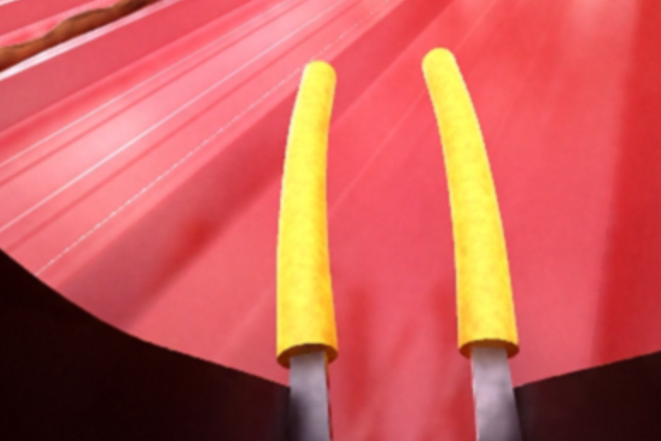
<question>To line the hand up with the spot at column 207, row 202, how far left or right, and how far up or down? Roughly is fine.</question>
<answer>You point straight at the spot at column 207, row 202 after moving 11 cm left and 1 cm up.</answer>
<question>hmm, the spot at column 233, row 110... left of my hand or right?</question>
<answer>The spot at column 233, row 110 is positioned to the gripper's left.</answer>
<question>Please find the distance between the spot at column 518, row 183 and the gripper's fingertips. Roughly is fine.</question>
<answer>Measured at the fingertips, my distance to the spot at column 518, row 183 is 18 cm.</answer>
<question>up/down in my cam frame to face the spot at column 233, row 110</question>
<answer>For the fingers to point right at the spot at column 233, row 110, the wrist-cam view says move up.</answer>
